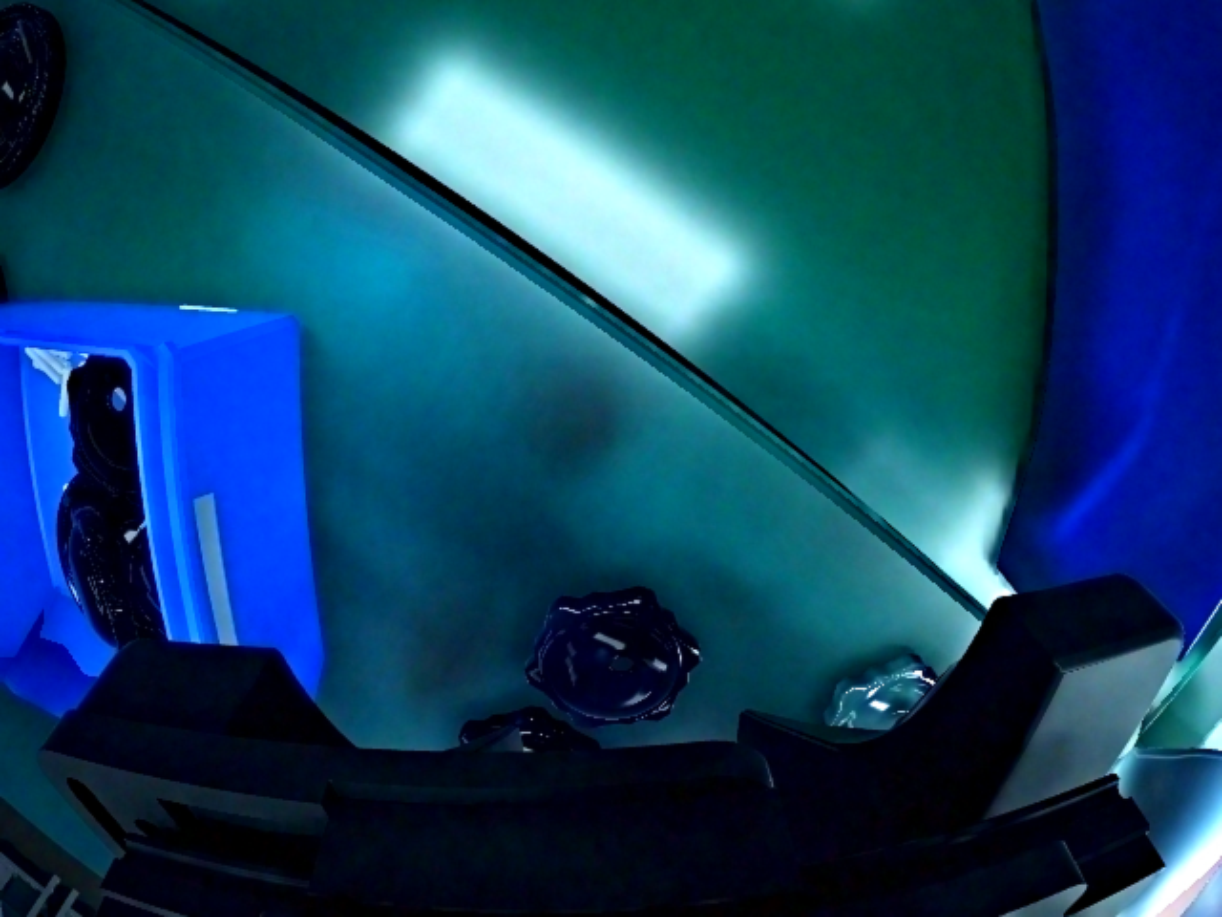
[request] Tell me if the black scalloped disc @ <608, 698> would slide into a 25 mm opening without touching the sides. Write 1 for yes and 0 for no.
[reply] 0
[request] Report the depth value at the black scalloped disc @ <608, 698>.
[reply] 165 mm
